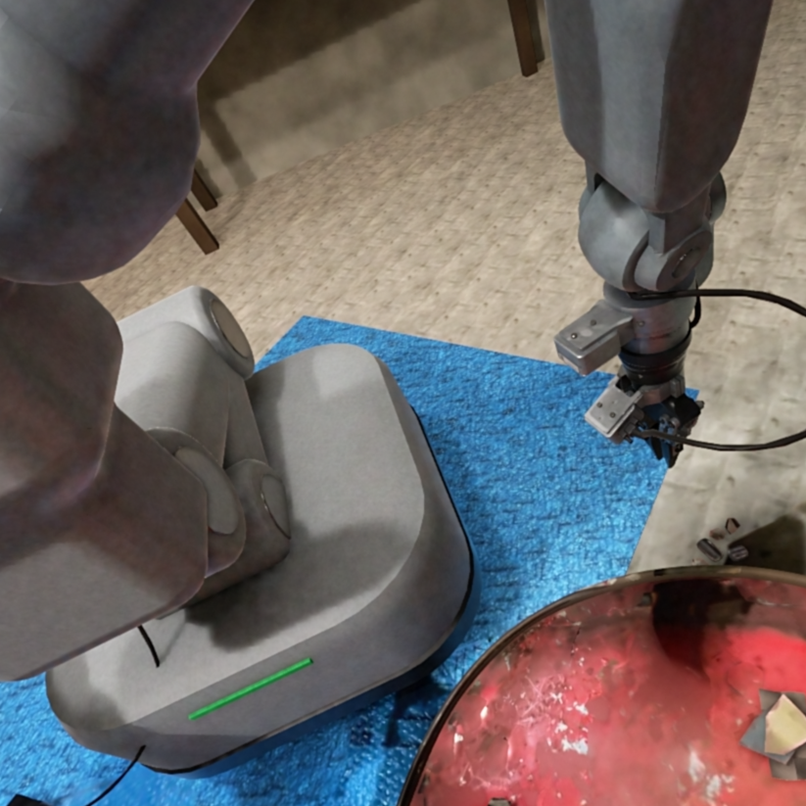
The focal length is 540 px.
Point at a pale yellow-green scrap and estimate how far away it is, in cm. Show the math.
Position in the image: (786, 733)
Opposite edges: (764, 748), (802, 713)
Size in the image = sqrt((802 - 764)^2 + (748 - 713)^2) = 52 px
True size: about 4.0 cm
Depth = focal length * true size / size in the image = 540 * 4.0 / 52 = 41.5 cm
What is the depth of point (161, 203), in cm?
27.4
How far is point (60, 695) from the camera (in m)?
0.67
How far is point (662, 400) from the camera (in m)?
0.52
